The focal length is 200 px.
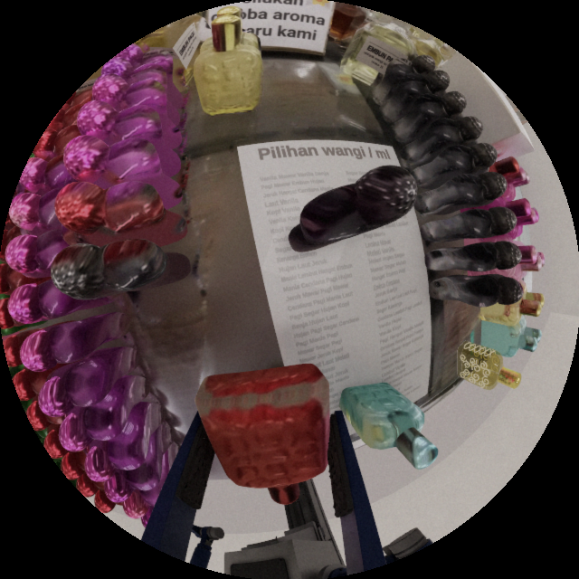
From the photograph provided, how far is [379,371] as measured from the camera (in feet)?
0.619

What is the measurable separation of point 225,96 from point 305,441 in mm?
266

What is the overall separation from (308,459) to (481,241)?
0.299m

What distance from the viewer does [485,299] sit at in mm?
117

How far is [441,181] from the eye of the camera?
0.158 meters

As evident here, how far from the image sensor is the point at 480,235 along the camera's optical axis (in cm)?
11.9

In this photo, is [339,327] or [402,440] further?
[339,327]

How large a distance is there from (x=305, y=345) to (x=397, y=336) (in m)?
0.103

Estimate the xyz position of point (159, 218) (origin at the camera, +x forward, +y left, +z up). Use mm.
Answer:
(97, 77, 42)

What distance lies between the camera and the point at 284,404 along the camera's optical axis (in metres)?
0.073

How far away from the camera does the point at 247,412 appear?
7.0cm

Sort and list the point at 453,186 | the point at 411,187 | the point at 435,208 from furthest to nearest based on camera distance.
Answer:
1. the point at 435,208
2. the point at 453,186
3. the point at 411,187

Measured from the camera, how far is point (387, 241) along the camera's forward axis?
0.180m

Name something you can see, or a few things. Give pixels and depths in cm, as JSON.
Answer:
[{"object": "purple bottle", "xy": [89, 375], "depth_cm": 7.8}, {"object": "red perfume bottle", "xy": [265, 407], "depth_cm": 7.1}, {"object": "black bottle", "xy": [445, 289], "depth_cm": 16.9}]

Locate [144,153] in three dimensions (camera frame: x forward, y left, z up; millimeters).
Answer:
(72, 80, 75)

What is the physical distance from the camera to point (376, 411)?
137mm

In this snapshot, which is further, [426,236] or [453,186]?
[426,236]

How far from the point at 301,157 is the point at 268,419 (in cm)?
20.1
